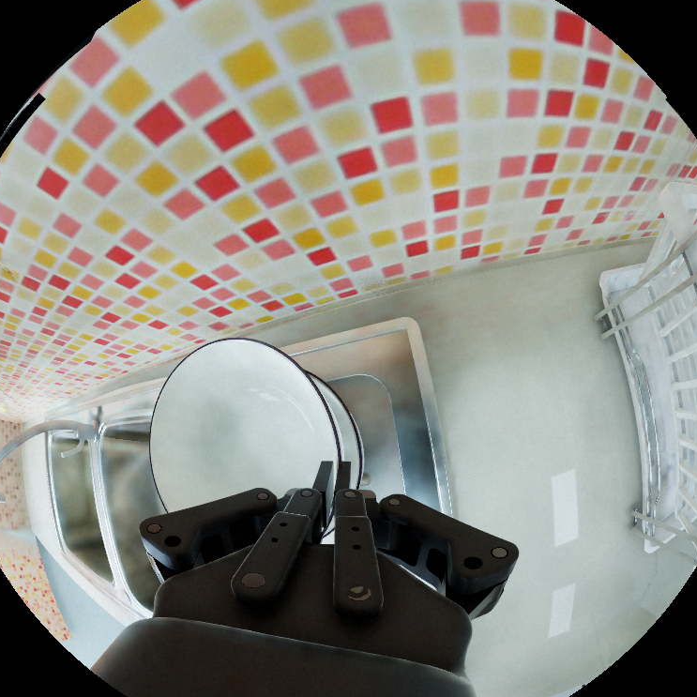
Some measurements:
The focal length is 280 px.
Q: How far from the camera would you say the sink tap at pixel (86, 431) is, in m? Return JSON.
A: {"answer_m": 0.371}
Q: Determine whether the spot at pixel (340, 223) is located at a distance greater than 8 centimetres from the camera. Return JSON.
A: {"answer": true}
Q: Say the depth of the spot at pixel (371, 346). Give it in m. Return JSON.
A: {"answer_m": 0.278}
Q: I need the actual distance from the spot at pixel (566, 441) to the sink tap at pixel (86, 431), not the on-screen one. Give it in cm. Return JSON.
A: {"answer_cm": 75.0}
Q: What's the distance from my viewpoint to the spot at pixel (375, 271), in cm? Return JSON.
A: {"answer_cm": 24.7}
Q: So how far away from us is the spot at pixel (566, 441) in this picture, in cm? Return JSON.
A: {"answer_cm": 20.1}
